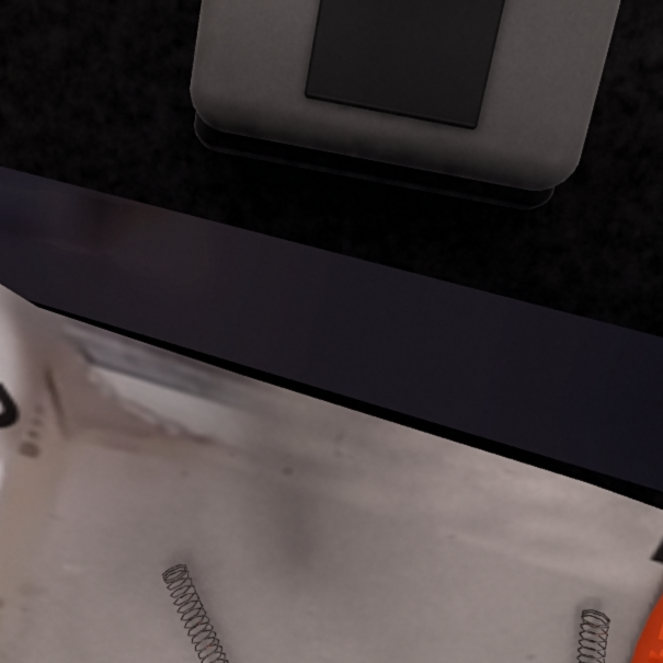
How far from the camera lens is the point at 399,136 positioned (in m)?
0.656

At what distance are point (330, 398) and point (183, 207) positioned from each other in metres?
0.375

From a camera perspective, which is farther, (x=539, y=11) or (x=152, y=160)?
(x=152, y=160)

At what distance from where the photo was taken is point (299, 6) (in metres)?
0.637

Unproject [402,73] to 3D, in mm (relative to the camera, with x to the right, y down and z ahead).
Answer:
(75, -280, 639)

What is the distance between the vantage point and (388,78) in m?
0.639

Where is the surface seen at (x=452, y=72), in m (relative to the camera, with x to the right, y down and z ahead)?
(0.130, -0.281, 0.642)

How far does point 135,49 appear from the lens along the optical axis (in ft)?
2.714

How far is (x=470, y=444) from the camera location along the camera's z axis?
0.883 metres

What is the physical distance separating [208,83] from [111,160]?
0.908 ft

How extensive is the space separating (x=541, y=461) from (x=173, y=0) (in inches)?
35.58

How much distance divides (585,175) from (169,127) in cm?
63.2

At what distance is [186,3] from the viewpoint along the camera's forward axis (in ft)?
2.714

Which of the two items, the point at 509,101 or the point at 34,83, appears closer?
the point at 509,101

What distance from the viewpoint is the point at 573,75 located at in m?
0.655

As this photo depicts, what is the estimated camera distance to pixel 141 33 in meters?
0.826

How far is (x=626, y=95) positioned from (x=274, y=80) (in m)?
0.548

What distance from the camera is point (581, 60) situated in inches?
25.77

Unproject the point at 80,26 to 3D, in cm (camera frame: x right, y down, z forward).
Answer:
(-37.1, -43.9, 82.2)

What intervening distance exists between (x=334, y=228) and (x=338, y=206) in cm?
3.3
